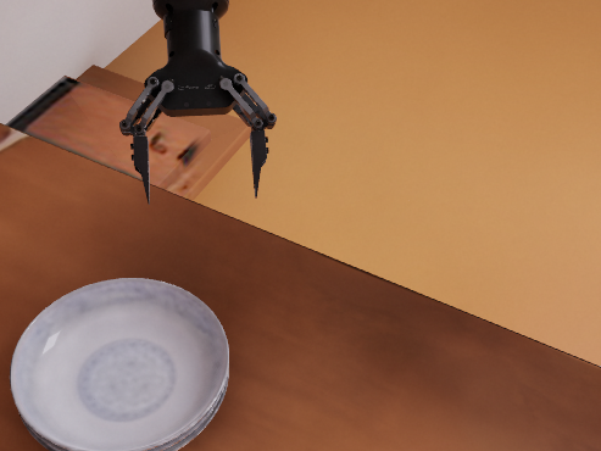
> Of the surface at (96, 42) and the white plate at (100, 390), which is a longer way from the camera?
The surface at (96, 42) sits farther back.
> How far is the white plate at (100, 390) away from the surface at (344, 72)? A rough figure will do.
Straight line: 2.0 meters.
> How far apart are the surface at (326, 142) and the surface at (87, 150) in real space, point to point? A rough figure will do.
They're about 0.6 meters apart.
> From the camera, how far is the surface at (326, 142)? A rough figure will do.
The camera is 2.5 meters from the surface at (326, 142).
